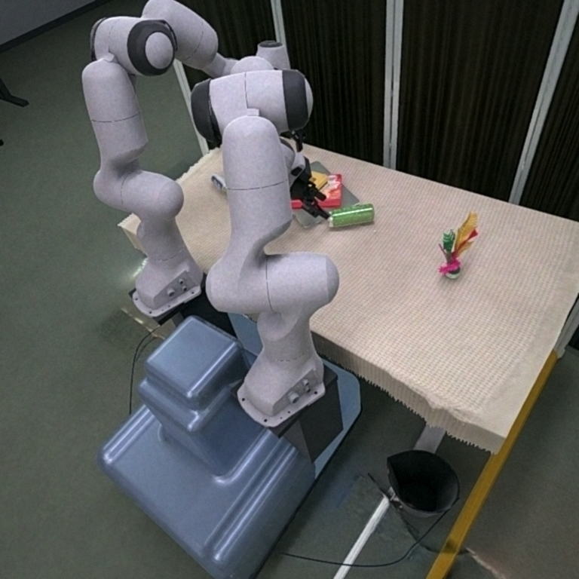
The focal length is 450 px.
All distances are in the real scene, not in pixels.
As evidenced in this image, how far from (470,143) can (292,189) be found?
3.248ft

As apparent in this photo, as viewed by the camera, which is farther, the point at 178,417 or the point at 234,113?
the point at 178,417

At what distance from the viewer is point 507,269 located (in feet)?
4.10

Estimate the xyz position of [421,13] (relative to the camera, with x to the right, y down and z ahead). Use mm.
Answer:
(475, -991, 1620)

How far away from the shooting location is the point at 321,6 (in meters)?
1.82

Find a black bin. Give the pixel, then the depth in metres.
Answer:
[426, 488], 1.585 metres

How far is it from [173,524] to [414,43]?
183.5 cm

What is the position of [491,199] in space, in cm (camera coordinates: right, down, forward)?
(64.4, -28.8, 144.3)

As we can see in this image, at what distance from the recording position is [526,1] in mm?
1446

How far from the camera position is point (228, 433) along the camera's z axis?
4.147 feet

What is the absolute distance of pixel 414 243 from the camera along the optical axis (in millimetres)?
1367

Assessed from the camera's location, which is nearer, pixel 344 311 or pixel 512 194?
pixel 344 311

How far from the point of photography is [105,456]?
1.43 m

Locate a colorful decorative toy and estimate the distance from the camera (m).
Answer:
(454, 273), 1.234 m

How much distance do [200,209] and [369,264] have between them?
2.187 feet

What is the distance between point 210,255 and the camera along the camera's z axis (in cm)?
146.2

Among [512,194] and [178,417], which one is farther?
[512,194]

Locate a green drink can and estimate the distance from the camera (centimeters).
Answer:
(368,215), 141.7 centimeters

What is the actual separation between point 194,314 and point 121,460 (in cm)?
52.0

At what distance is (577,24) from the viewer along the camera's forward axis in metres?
1.40
